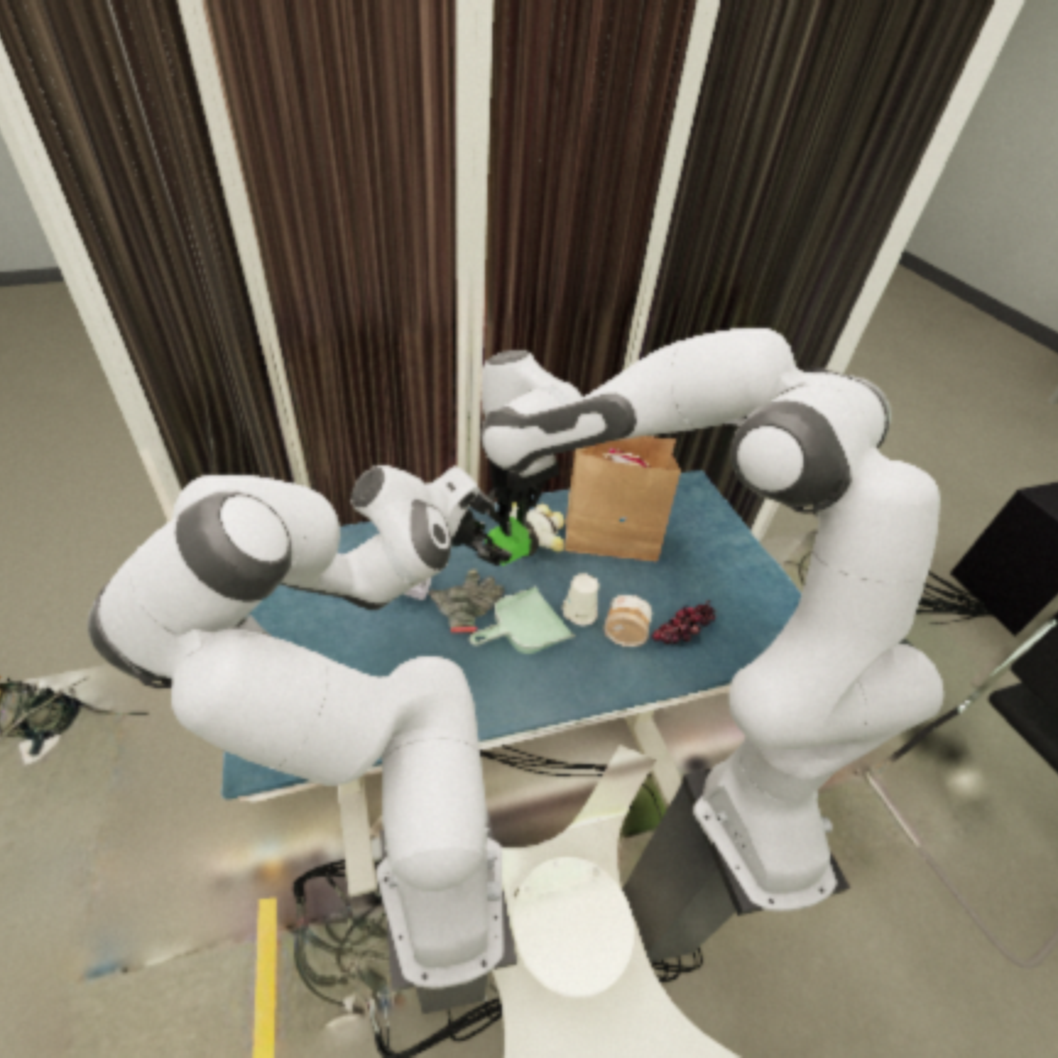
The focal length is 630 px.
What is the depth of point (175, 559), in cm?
52.2
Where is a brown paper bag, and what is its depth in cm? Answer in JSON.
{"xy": [642, 532], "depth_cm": 135.6}
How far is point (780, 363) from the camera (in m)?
0.69
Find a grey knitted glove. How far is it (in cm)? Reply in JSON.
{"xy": [454, 601], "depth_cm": 130.0}
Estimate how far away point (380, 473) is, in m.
0.92
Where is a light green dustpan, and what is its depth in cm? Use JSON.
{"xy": [520, 608], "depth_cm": 131.0}
